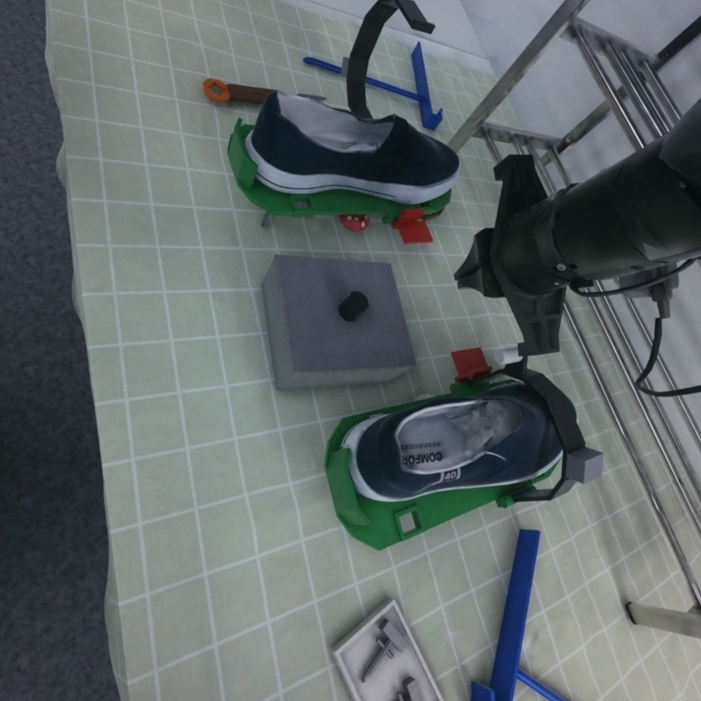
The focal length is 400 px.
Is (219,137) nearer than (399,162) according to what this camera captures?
No

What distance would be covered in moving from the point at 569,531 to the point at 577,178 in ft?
1.90

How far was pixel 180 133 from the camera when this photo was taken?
429mm

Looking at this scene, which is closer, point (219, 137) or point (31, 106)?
point (219, 137)

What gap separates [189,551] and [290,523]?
8.0 cm

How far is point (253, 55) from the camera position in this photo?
521mm

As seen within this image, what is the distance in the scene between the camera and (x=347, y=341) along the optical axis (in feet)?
1.18

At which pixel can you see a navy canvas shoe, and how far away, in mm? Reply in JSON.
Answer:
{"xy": [344, 143], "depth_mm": 439}

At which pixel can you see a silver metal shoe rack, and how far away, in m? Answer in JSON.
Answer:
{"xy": [647, 67], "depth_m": 0.523}

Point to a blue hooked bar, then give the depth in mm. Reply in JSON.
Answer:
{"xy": [509, 658], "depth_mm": 362}

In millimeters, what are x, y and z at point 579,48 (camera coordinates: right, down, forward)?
(256, -338, 450)

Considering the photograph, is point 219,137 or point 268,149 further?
point 219,137

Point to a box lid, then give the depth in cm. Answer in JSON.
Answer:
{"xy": [347, 306], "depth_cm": 35.1}

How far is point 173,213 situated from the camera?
39.3 cm

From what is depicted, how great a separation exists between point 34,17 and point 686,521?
2064 mm

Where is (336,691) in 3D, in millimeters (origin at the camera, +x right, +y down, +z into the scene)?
(-11, 263, 310)

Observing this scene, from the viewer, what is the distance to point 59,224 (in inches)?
42.03

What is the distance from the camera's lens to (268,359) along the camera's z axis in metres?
0.38

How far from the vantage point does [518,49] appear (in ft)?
2.52

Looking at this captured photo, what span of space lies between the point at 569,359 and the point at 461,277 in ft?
1.07

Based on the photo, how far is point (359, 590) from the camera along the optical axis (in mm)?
344
